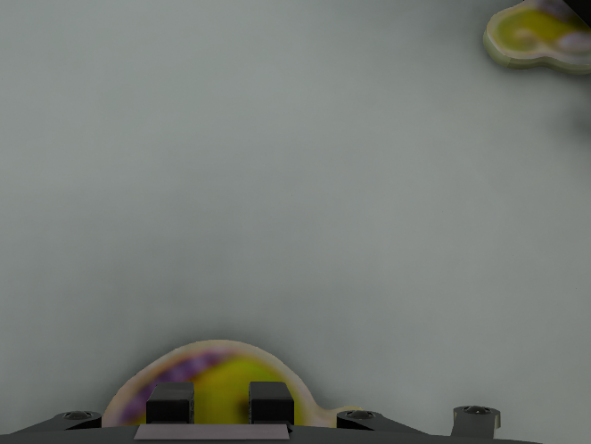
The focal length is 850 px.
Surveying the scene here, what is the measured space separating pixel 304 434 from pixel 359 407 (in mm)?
70

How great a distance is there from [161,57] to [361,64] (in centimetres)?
5.4

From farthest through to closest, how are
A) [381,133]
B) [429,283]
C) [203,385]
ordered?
[381,133] > [429,283] > [203,385]

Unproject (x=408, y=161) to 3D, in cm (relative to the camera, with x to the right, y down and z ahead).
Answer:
(2.8, -1.5, 21.5)

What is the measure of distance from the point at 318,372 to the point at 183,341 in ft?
0.10

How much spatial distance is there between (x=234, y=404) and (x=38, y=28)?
0.12 metres

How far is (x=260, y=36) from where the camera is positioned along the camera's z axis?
9.18 inches

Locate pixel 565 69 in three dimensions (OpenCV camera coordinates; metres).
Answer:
(0.072, -0.041, 0.230)

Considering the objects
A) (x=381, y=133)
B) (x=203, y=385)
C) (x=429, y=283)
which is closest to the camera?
(x=203, y=385)

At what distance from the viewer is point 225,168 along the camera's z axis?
211mm

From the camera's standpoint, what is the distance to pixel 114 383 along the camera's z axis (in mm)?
182

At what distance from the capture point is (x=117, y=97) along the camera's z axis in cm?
22.0

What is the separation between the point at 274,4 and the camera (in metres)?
0.24

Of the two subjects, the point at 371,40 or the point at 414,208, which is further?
the point at 371,40

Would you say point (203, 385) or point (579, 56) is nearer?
point (203, 385)

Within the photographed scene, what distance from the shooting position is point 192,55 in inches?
8.99

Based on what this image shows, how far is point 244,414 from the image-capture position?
0.578 ft

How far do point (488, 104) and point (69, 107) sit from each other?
11.0cm

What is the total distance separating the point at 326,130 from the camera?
0.717 ft

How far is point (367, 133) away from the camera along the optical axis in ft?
0.72

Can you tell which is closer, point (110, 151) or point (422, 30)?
point (110, 151)

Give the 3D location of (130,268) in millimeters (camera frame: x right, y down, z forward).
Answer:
(-38, 11, 196)

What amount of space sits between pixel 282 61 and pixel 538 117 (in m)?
0.07
